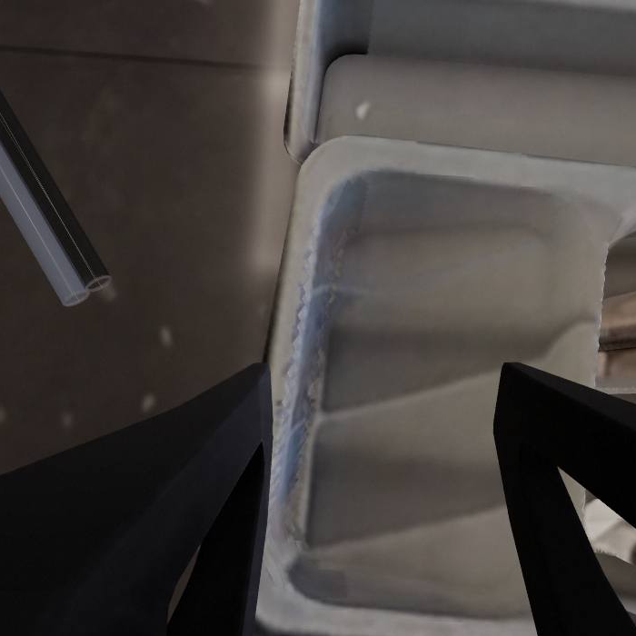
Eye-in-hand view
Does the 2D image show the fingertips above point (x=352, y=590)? Yes.
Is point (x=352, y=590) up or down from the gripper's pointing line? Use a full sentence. For pointing at point (x=352, y=590), the required vertical shift in the gripper frame is down.
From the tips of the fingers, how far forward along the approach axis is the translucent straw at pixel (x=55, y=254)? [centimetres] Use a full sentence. The translucent straw at pixel (x=55, y=254) lies ahead of the gripper tips, along the gripper axis, by 3.8 centimetres.
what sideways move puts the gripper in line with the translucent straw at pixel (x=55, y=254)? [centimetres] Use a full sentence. The left/right displacement of the translucent straw at pixel (x=55, y=254) relative to the tool tip is 6.9 centimetres to the left.
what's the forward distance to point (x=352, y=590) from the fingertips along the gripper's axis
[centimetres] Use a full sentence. Only counting the approach direction, point (x=352, y=590) is forward of the fingertip plane by 5.5 centimetres.
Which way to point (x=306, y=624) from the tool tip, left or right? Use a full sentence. Compared with the jaws, point (x=306, y=624) is off to the left.
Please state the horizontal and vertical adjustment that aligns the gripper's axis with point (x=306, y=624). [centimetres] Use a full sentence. Aligning the claw with point (x=306, y=624) in gripper coordinates takes 1.7 centimetres to the left and 11.0 centimetres down.
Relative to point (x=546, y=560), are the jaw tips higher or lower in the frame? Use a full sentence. In the frame, the jaw tips appear higher than point (x=546, y=560).
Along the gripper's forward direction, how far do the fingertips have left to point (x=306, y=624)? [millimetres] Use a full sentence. The axial distance from the jaws to point (x=306, y=624) is 38 millimetres.
